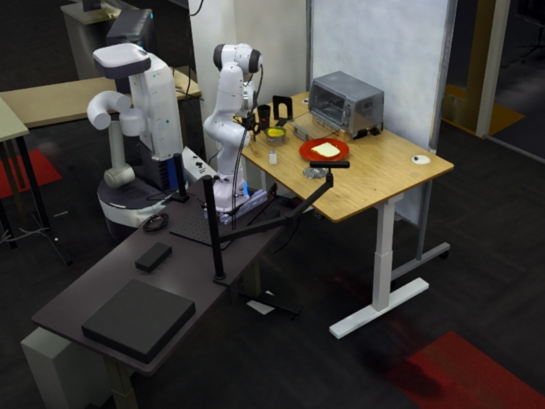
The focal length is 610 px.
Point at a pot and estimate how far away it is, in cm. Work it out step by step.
Pixel: (281, 140)
Edge pixels: (265, 135), (285, 135)
Size in pixels = 285 - 265 = 20 px
True size ≈ 11.0 cm
Depth = focal length * true size / size in pixels = 610 * 11.0 / 20 = 335.5 cm
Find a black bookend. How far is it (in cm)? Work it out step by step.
Pixel: (275, 101)
Edge pixels: (282, 96), (283, 125)
Size in pixels = sqrt((283 - 282)^2 + (125 - 96)^2) = 29 px
True size ≈ 16.3 cm
Depth = focal length * true size / size in pixels = 610 * 16.3 / 29 = 342.9 cm
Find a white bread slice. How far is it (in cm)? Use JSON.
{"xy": [331, 153], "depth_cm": 313.2}
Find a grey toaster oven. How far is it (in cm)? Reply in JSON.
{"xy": [337, 108], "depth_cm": 342.3}
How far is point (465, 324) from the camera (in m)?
3.26
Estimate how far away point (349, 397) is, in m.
2.90
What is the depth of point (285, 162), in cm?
312.3
